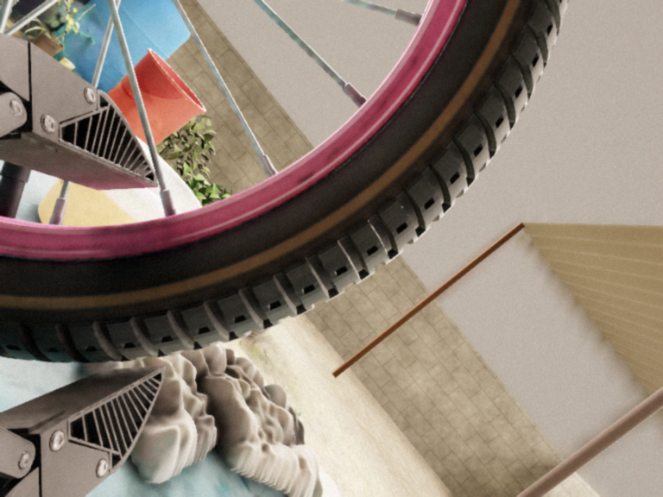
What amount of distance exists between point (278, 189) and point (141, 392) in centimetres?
8.9

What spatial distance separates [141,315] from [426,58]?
14.1 cm

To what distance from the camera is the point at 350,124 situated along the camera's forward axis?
0.522 feet

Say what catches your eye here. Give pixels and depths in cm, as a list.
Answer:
- pink rimmed bicycle wheel (457, 53): 15.4 cm

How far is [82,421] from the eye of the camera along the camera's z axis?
0.390ft

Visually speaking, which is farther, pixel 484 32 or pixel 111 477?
pixel 111 477

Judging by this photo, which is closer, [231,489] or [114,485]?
[114,485]

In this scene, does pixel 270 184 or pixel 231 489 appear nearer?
pixel 270 184

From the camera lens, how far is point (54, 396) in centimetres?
13.5

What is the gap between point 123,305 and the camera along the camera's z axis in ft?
0.475

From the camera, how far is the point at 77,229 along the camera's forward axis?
0.157m

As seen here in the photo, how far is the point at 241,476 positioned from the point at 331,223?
0.840ft

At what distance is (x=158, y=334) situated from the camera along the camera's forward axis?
14.7 centimetres

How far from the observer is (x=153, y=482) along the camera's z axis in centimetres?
24.3

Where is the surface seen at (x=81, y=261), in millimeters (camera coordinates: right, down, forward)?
(-92, 5, 155)

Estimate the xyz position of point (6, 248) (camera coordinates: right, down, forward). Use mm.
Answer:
(-120, 0, 154)

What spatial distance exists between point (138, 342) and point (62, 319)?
2.7 centimetres

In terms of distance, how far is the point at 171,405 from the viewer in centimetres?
26.7
